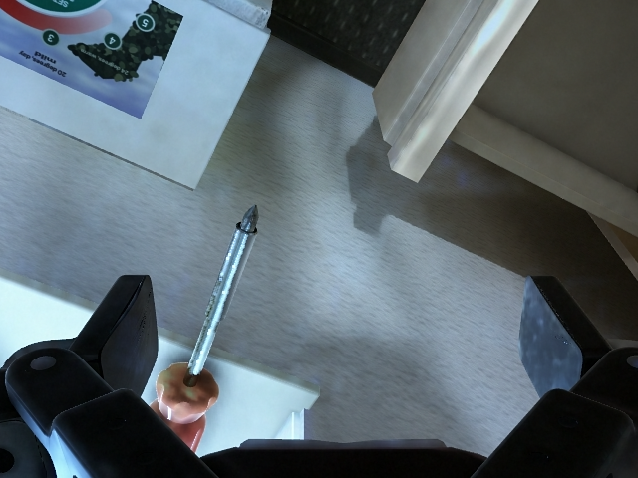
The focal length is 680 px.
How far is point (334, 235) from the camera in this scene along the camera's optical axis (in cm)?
52.8

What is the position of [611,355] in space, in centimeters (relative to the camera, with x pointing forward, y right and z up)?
(11.4, 5.0, -2.0)

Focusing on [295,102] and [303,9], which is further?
[303,9]

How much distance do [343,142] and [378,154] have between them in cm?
4.7

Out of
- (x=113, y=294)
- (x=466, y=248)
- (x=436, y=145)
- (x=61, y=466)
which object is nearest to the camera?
(x=61, y=466)

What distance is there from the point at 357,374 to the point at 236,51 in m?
0.213

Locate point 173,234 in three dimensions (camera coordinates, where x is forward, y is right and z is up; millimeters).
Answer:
(422, -90, 3)

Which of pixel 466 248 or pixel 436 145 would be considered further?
pixel 466 248

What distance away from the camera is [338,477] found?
0.089m

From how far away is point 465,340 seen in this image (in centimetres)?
49.7

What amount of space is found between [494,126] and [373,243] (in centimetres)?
13.9

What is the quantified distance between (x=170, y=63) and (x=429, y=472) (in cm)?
38.1

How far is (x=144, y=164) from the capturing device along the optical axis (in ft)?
1.519

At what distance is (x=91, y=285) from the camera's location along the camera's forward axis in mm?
350

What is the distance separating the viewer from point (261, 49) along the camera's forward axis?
0.423 meters

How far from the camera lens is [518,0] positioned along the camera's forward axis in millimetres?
351

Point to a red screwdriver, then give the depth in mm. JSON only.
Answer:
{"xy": [189, 400], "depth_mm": 313}

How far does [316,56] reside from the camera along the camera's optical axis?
3.024 feet
